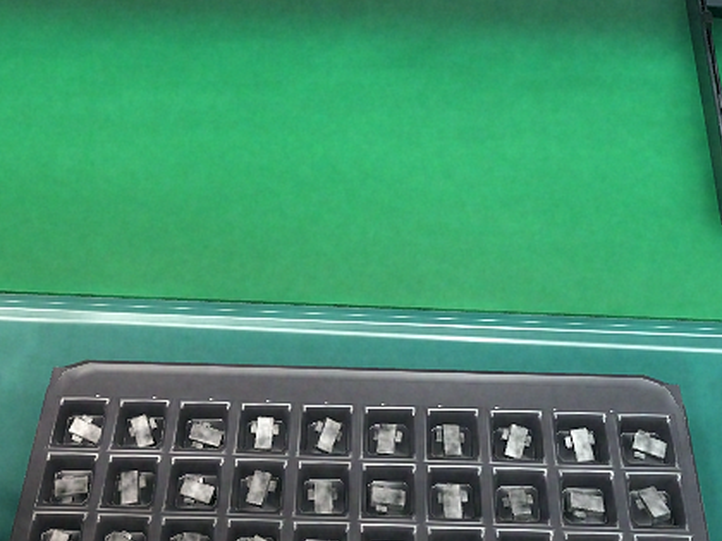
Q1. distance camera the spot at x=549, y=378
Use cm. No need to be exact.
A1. 22 centimeters

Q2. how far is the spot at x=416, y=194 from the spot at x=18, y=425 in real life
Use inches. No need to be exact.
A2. 6 inches

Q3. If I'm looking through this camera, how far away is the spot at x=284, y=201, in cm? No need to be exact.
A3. 31 centimeters

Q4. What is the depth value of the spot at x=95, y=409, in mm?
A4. 221 millimeters

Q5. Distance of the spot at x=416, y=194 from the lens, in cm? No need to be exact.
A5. 31 centimeters

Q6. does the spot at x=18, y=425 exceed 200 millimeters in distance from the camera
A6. Yes

